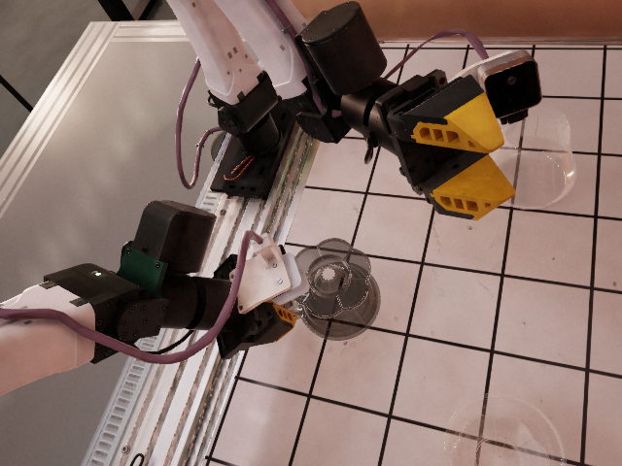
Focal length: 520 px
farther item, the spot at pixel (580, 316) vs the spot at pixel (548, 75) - the spot at pixel (548, 75)
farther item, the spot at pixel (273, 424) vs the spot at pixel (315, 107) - the spot at pixel (273, 424)
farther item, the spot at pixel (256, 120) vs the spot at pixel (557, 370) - the spot at pixel (256, 120)
